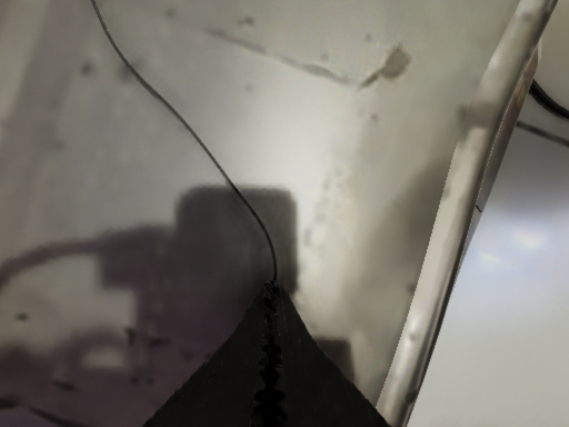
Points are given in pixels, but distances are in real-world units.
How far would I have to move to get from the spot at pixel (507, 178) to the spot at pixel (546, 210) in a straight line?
4.6 centimeters.

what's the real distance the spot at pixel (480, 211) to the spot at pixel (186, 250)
20.0 centimeters.

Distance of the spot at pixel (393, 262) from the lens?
10.4 centimeters.

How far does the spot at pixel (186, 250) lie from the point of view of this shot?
9.9 centimeters.

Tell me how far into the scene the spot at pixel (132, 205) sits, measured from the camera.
9.8 centimeters.

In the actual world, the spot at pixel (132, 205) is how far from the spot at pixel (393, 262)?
10.0 centimeters.

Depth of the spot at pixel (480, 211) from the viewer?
19.5 centimeters.

